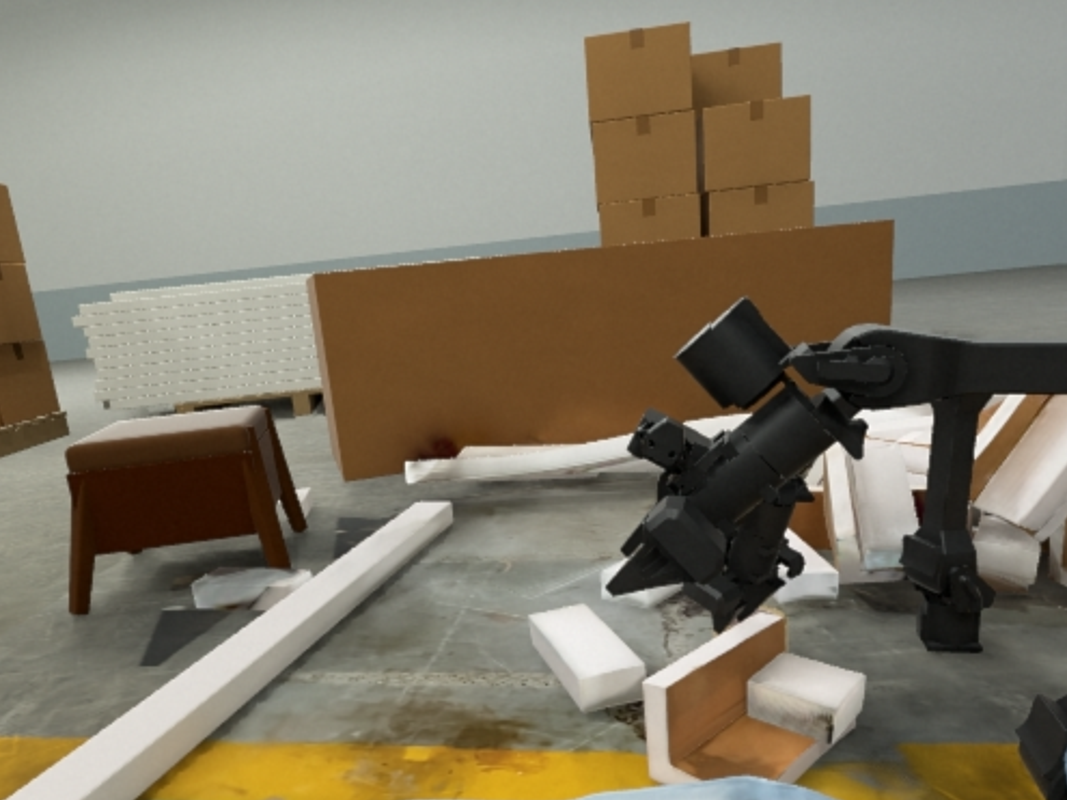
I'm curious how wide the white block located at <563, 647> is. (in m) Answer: 0.10
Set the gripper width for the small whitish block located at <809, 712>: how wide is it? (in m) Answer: 0.12
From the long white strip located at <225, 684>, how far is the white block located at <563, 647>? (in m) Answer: 0.45
